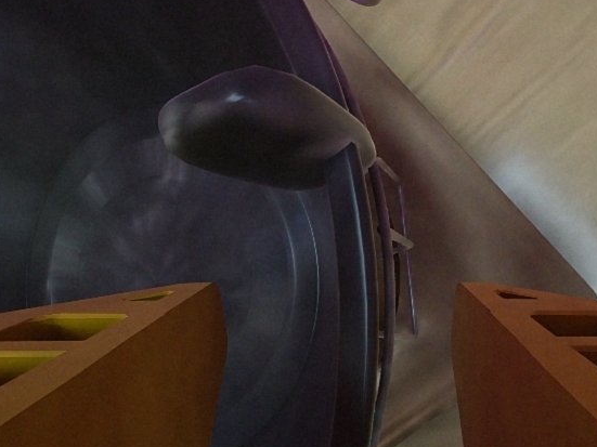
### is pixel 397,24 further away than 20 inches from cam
No.

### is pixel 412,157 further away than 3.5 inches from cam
Yes.

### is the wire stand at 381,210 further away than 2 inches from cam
Yes.

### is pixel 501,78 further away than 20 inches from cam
No.

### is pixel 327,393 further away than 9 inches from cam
No.

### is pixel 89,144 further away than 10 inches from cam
No.

